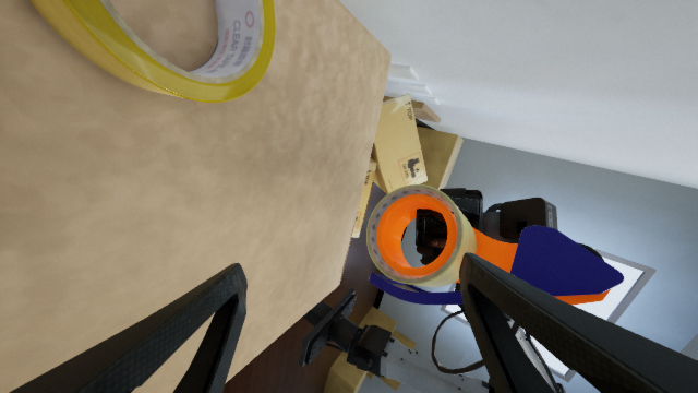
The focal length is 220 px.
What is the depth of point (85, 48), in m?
0.104
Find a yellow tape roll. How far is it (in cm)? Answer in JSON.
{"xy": [250, 54], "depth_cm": 14.6}
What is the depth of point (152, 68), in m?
0.106
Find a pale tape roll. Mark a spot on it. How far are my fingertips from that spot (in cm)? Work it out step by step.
Where the fingertips would meet: pixel (350, 272), depth ≈ 9.6 cm
Pale tape roll: pixel (470, 246), depth ≈ 18.0 cm
Ahead = object depth - fingertip depth = 18.0 - 9.6 = 8.4 cm
Right of the fingertips ≈ 9.8 cm
Down from the fingertips ≈ 0.8 cm
Distance = √(ahead² + right² + down²) = √(8.4² + 9.8² + 0.8²) = 12.9 cm
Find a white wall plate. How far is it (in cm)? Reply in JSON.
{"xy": [396, 73], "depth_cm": 60.0}
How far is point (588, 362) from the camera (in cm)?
4.5
